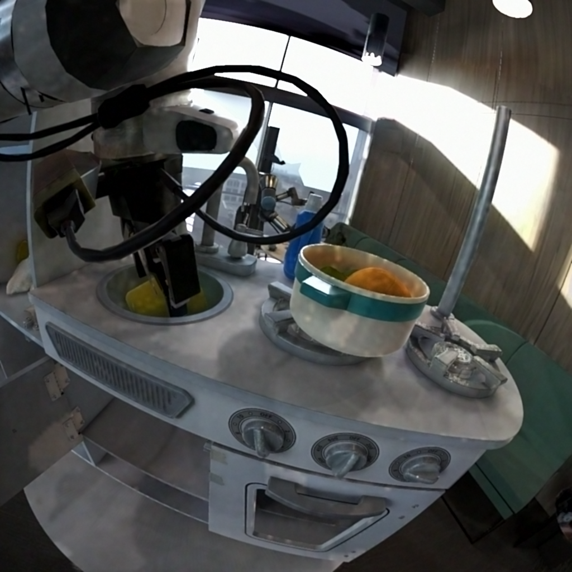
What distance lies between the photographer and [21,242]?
14.27 inches

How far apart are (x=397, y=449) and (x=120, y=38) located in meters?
0.323

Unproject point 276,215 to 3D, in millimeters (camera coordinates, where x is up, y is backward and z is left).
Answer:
(446, -1788, 62)

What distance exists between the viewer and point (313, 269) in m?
0.218

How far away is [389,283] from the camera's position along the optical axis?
211 millimetres

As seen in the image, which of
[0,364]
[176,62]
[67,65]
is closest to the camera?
[67,65]

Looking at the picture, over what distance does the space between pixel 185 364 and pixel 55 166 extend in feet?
0.614

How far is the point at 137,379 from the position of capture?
0.742 feet

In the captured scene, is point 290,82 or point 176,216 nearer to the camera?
point 176,216

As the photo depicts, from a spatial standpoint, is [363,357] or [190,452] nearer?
[363,357]

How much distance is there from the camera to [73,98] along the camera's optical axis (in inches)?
3.80

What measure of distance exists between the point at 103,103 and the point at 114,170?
7.8cm

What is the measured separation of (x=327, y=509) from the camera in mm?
213

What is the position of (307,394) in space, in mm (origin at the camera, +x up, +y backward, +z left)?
(-83, -210, -17)

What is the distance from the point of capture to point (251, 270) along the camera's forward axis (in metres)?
0.405

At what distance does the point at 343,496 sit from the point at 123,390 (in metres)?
0.249

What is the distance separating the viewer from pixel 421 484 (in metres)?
0.217
